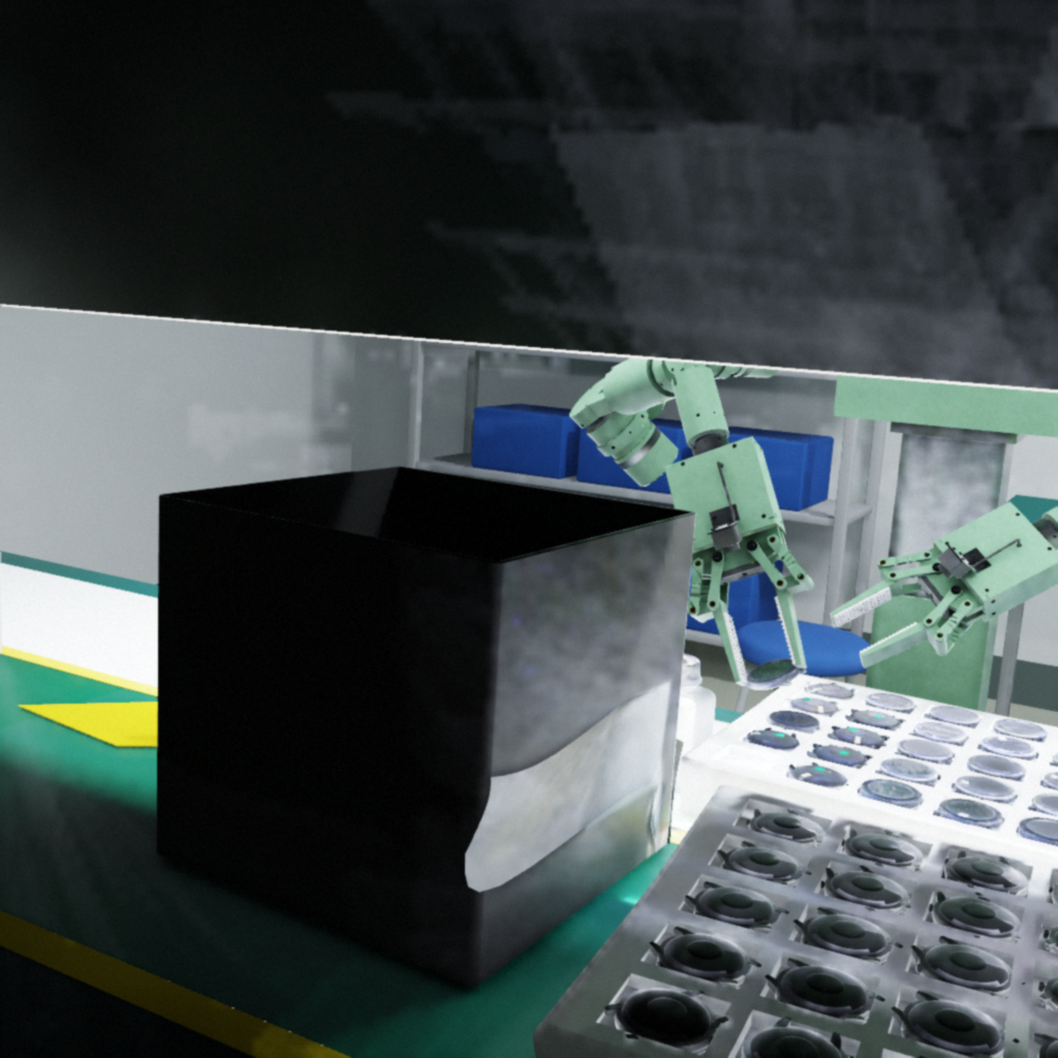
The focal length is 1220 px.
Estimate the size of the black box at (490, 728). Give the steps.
Actual size ≈ 41.4 cm
Endpoints: (157, 711), (677, 739)
Size in the image = √((677 − 157)² + (739 − 711)²) = 521 px
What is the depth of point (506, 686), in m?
0.784
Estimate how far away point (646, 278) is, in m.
1.004
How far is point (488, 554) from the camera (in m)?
1.110
